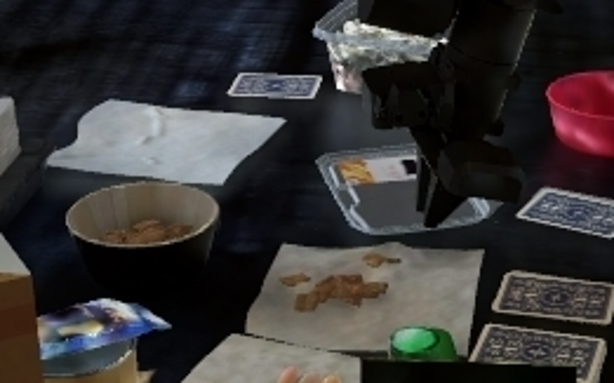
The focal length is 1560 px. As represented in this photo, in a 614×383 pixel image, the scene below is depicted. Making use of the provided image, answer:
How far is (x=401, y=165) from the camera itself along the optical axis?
1406 millimetres

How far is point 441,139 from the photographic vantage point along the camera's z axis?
4.168 ft

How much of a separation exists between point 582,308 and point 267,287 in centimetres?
24.1

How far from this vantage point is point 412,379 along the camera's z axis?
2.549 feet

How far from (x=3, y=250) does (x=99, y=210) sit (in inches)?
23.68

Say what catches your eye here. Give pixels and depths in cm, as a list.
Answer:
- white napkin (224, 146): 146.4 cm
- pink bowl (586, 106): 149.8 cm

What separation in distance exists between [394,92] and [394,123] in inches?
0.91

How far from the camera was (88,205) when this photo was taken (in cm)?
121.8

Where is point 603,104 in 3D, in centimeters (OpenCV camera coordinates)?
(28.6, -8.4, 149.9)

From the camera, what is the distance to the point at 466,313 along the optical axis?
3.790 feet

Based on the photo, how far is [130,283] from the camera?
116.2 centimetres

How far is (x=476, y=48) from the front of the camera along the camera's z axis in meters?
1.188

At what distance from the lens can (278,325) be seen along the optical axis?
45.25 inches

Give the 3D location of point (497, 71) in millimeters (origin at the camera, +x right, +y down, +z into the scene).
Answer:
(146, -92, 1196)
